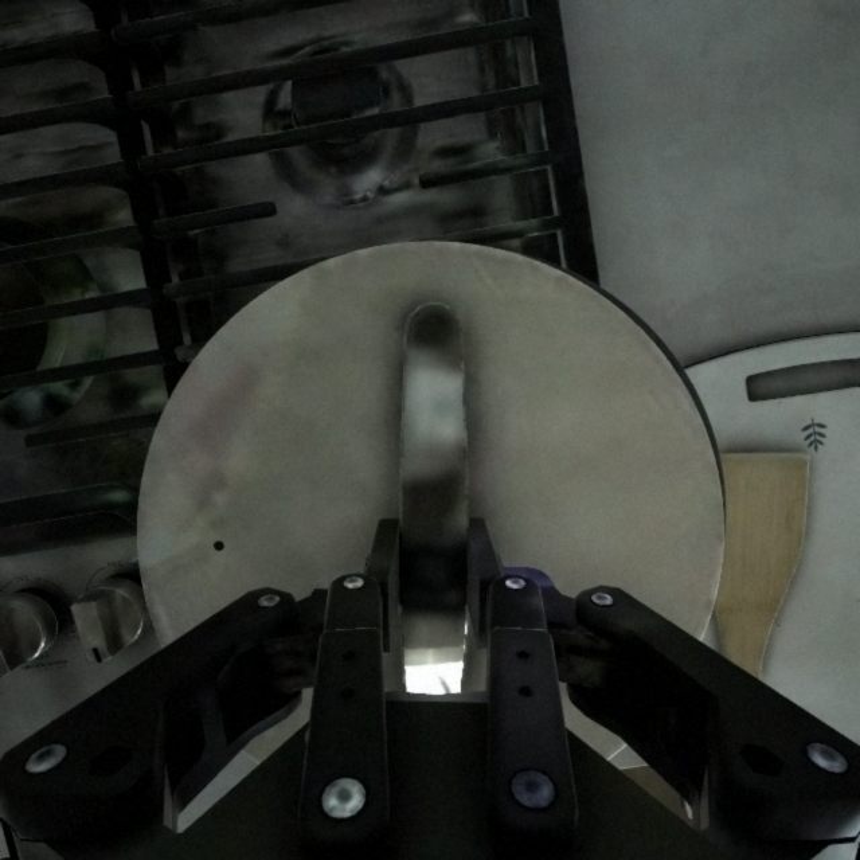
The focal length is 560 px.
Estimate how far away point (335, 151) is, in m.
0.346
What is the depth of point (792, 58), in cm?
34.5
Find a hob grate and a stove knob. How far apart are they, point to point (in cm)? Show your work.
Hob grate: at (556, 113), depth ≈ 30.6 cm
Stove knob: at (106, 630), depth ≈ 32.8 cm
Difference in the image plane ≈ 38.5 cm
Depth difference = 32.8 - 30.6 = 2.2 cm
Distance = sqrt(difference in the image plane^2 + depth difference^2) = sqrt(38.5^2 + 2.2^2) = 38.6 cm
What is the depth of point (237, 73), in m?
0.308
